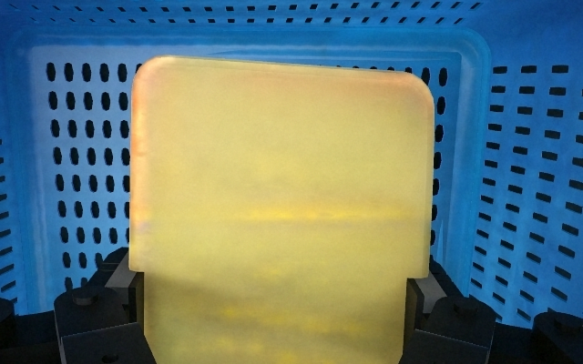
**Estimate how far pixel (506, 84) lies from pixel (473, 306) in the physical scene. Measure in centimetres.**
around 13.5 centimetres

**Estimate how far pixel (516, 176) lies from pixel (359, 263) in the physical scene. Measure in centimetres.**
around 11.7 centimetres

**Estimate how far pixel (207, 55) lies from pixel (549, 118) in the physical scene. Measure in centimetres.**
around 13.4 centimetres

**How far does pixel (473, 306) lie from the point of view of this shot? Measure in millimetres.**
around 111 millimetres

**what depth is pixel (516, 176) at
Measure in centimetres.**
around 21.6 centimetres

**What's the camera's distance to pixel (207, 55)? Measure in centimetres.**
around 23.0 centimetres

